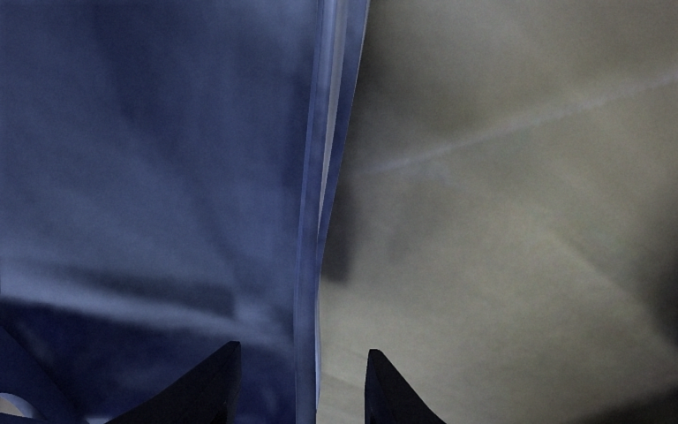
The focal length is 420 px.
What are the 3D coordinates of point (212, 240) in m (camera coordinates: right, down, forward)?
(-0.029, 0.007, 0.097)

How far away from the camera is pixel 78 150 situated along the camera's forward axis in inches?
3.20

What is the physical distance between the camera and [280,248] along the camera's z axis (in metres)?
0.09

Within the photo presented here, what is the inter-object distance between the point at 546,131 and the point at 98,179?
0.318ft

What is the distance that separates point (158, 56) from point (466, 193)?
75 millimetres

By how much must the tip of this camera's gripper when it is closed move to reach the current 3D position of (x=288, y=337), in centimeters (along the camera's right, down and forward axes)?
(-0.6, -0.3, 1.3)

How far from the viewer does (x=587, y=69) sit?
0.278 feet

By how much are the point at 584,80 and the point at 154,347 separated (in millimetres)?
146

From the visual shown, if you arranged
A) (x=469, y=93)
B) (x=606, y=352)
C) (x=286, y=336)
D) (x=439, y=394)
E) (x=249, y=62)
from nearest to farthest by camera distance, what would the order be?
(x=249, y=62) < (x=469, y=93) < (x=286, y=336) < (x=606, y=352) < (x=439, y=394)

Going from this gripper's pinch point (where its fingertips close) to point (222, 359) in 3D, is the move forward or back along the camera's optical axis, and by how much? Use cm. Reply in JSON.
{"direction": "back", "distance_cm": 1.8}

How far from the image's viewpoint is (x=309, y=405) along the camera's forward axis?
0.09 metres

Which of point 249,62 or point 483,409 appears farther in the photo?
point 483,409

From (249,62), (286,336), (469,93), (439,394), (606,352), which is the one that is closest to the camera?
(249,62)

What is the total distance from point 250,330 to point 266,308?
0.057 feet

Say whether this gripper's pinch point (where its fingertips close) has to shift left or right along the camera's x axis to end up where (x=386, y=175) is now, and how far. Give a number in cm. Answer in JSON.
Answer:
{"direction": "right", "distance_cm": 2.1}

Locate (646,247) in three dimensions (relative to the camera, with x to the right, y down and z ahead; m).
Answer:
(0.086, 0.010, 0.117)

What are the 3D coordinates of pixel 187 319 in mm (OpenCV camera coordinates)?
(-45, 32, 126)

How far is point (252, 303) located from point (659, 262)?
116 mm

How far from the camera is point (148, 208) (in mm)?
91

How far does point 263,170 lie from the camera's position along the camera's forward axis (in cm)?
8.1

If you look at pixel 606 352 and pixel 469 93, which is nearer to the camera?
pixel 469 93

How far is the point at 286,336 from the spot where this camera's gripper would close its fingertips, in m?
0.01

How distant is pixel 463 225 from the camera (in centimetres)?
11.4

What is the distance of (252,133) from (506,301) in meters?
0.10

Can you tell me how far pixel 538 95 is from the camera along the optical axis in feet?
0.29

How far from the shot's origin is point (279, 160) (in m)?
0.08

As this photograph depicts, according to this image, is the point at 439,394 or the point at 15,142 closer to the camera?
the point at 15,142
